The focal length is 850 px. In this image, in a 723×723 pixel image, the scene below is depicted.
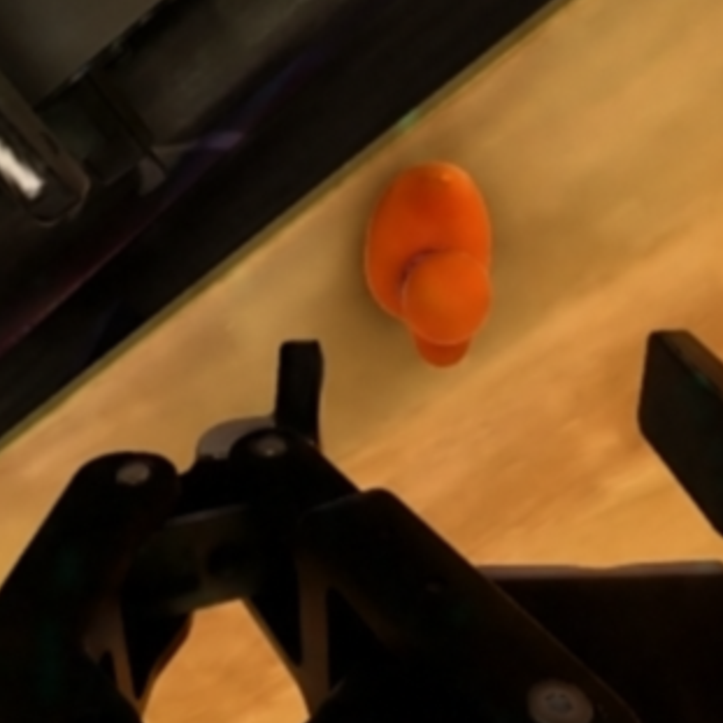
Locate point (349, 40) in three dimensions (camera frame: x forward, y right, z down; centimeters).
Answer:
(92.3, -1.5, -35.5)

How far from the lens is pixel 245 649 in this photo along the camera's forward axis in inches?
12.66

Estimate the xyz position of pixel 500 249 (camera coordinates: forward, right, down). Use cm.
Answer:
(26.4, 4.2, -3.5)

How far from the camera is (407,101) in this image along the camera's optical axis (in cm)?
95.6

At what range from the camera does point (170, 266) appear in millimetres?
1012

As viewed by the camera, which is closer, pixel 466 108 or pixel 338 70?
pixel 466 108

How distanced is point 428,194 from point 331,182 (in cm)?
4.6

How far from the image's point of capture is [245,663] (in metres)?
0.32

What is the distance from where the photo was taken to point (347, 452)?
0.950 feet

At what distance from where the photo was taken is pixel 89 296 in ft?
3.35

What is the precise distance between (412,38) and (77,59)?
75.3 centimetres

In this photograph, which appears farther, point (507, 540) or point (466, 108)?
point (507, 540)

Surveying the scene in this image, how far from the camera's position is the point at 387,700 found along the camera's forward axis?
80mm

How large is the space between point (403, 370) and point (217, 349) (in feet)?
0.20

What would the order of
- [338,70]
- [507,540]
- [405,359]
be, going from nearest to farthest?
[405,359], [507,540], [338,70]

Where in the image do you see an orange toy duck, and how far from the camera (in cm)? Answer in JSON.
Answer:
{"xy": [445, 219], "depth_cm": 23.3}

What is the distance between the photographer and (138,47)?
2.978 ft

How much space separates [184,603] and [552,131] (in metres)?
0.19
